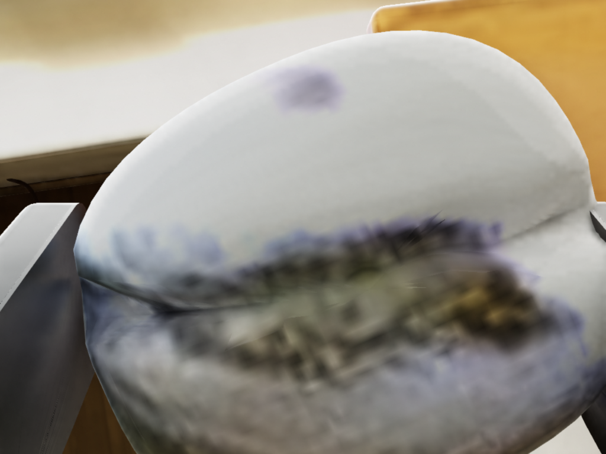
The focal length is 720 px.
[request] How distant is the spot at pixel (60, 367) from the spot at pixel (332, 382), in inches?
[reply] 1.2 inches
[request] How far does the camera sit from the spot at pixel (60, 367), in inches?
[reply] 3.0 inches
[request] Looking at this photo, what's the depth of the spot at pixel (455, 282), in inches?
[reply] 2.7 inches
